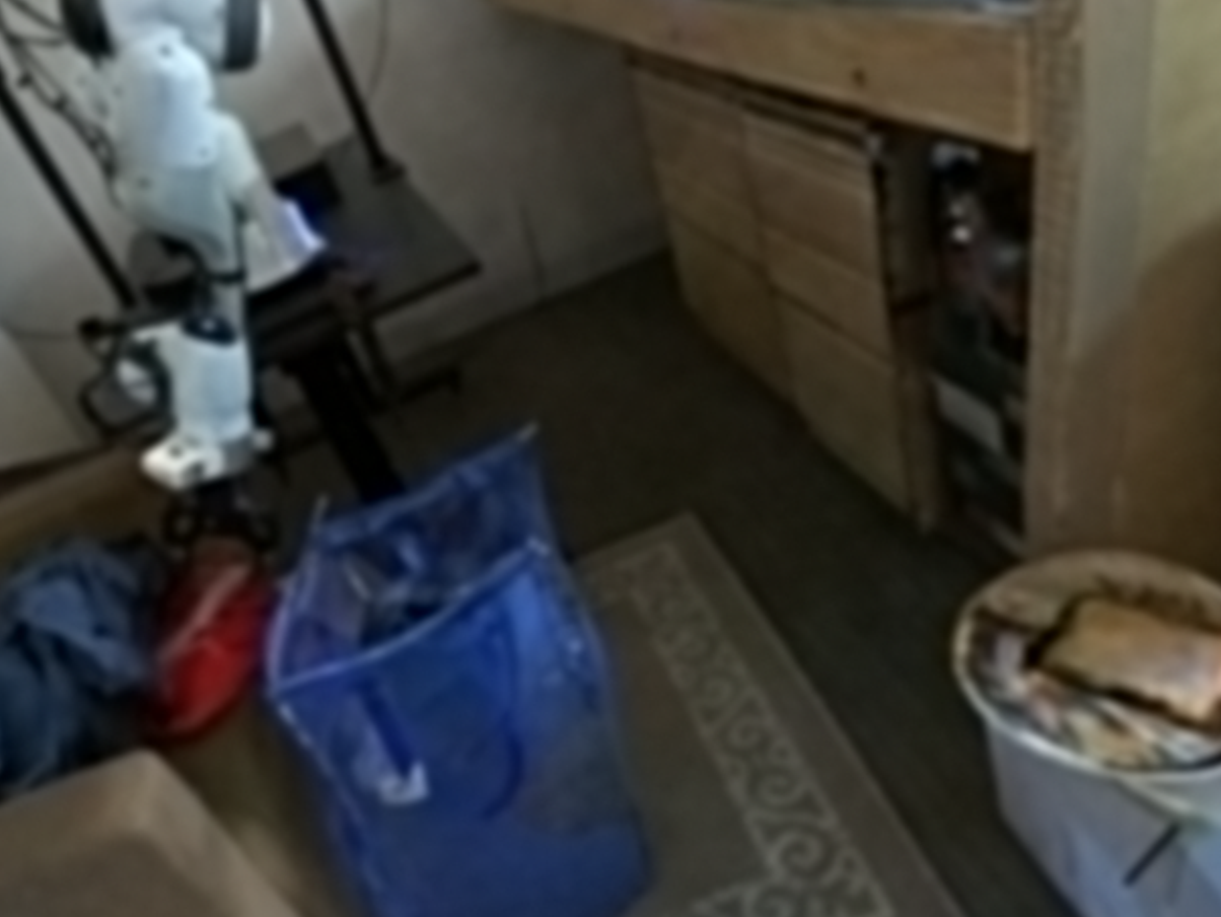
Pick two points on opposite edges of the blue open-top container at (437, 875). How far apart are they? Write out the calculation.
Physical size ≈ 39.0 cm
Opposite edges: (316, 793), (616, 699)
Size in pixels = √((616 - 316)² + (793 - 699)²) = 314 px
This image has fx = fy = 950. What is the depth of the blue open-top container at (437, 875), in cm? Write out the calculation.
Distance = focal length × physical size / size in pixels = 950 × 39.0 / 314 = 118.0 cm
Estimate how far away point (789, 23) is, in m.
1.12
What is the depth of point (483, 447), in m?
2.42
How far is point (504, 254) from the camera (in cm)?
290.3
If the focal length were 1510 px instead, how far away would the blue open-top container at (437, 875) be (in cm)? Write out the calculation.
Distance = focal length × physical size / size in pixels = 1510 × 39.0 / 314 = 187.5 cm
